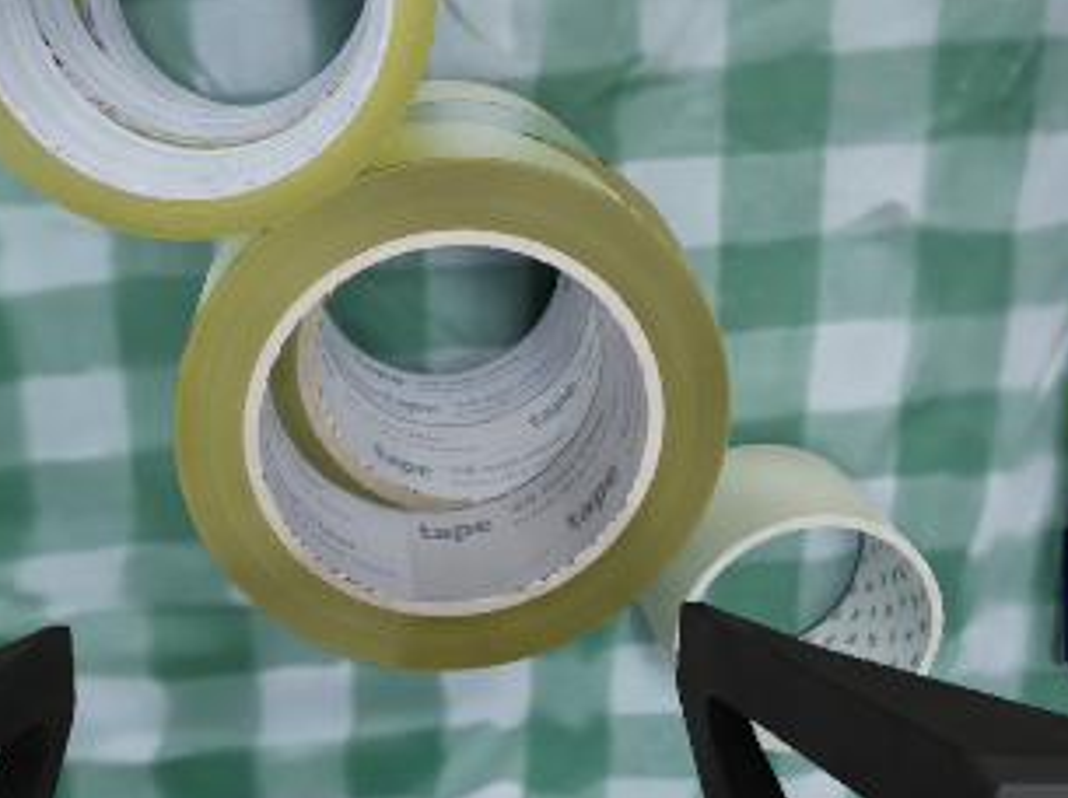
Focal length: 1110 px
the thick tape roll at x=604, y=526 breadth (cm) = 11.3
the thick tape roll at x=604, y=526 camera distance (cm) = 23.5
